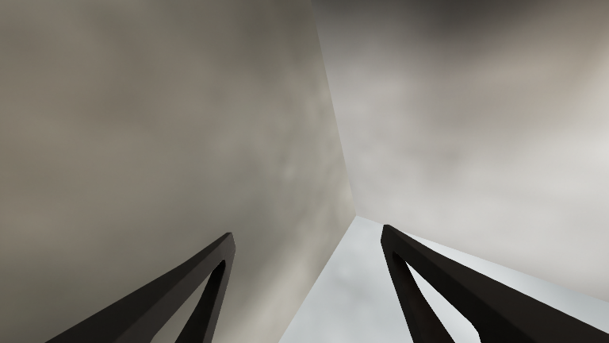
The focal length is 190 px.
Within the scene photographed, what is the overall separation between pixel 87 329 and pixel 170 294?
1.8cm

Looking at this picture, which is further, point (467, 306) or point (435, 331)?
point (435, 331)

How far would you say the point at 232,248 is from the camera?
0.366 ft

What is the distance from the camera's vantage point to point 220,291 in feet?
0.315

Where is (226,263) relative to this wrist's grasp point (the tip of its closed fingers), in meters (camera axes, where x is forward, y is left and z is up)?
(-0.011, 0.044, -0.011)

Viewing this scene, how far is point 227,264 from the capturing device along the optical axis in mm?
103

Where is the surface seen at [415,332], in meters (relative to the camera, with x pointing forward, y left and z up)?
(0.083, -0.049, -0.070)

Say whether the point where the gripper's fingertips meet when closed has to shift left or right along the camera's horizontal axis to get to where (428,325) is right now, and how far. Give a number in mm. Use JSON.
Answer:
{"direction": "right", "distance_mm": 51}

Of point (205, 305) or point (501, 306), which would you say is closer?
point (501, 306)

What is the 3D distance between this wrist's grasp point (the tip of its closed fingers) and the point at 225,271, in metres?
0.048

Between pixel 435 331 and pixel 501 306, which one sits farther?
pixel 435 331

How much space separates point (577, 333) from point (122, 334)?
106 millimetres

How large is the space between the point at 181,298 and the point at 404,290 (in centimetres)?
9.5

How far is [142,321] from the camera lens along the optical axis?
0.052 metres

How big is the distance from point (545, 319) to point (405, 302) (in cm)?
5.2

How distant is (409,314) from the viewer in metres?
0.086

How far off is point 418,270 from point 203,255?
3.65 inches

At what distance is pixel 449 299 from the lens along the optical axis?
0.063 m

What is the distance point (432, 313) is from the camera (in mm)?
84

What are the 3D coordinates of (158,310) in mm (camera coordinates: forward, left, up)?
(58, 45, -43)

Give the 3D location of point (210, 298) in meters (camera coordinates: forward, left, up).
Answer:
(0.091, 0.046, -0.061)

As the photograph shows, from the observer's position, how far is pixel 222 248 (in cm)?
9.8

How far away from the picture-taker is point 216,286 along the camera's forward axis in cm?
9.5
